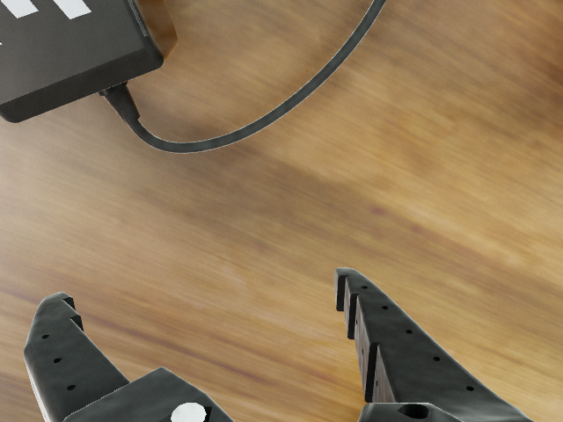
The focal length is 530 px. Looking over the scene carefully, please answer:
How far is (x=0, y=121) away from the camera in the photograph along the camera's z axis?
18.4cm

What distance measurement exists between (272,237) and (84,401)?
11.9cm

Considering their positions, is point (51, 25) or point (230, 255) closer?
point (51, 25)

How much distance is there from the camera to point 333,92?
18.3 centimetres

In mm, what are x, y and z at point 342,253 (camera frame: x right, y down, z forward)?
(24, 17, 212)

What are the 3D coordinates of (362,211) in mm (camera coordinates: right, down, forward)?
(31, 0, 204)

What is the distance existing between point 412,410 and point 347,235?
13.0 centimetres

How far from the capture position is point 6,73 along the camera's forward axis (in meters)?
0.119

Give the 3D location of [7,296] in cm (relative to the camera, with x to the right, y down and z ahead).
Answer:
(-11.2, 3.5, 21.6)

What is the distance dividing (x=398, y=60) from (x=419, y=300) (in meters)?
0.101

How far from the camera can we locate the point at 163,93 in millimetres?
181

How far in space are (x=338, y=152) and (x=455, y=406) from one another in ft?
0.381

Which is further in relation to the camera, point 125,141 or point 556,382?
point 556,382

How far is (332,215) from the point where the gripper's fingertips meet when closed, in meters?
0.059

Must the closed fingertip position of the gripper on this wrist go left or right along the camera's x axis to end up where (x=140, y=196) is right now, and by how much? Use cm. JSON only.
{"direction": "left", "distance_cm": 5.2}

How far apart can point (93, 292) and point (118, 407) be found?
0.484 feet

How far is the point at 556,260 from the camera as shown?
0.217m

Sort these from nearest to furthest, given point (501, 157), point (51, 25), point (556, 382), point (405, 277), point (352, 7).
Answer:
point (51, 25) < point (352, 7) < point (501, 157) < point (405, 277) < point (556, 382)

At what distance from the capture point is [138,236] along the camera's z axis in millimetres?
206

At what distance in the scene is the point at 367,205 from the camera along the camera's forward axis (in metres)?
0.203

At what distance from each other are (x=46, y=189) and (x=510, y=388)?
220 mm

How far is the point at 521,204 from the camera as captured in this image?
0.204 metres

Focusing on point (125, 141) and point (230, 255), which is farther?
point (230, 255)

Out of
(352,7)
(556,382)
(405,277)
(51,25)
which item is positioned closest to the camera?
(51,25)

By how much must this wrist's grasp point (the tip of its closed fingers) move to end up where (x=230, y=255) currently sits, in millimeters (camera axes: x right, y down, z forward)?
(-19, 0, 60)

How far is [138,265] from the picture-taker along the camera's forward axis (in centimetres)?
21.1

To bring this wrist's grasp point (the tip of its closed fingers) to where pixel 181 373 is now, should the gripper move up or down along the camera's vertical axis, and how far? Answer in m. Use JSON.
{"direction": "down", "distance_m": 0.055}
